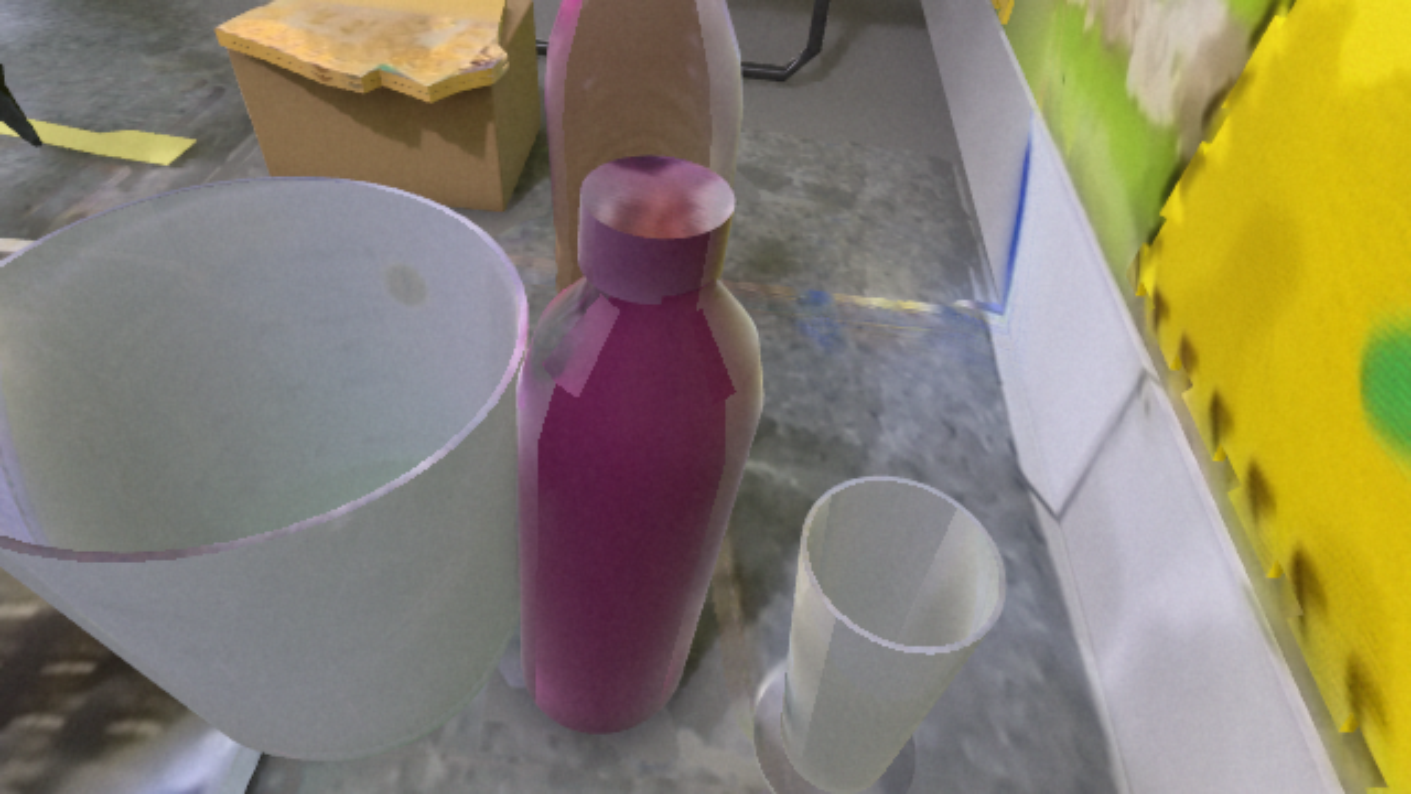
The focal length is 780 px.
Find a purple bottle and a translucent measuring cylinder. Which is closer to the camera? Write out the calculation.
Purple bottle: pixel (675, 402), depth ≈ 15.2 cm
Translucent measuring cylinder: pixel (911, 550), depth ≈ 20.8 cm
Compare the depths: 15.2 < 20.8
Answer: purple bottle
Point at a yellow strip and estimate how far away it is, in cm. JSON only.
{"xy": [120, 140], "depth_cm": 47.3}
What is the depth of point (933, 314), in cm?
43.0
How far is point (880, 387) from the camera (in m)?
0.39
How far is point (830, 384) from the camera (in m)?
0.38
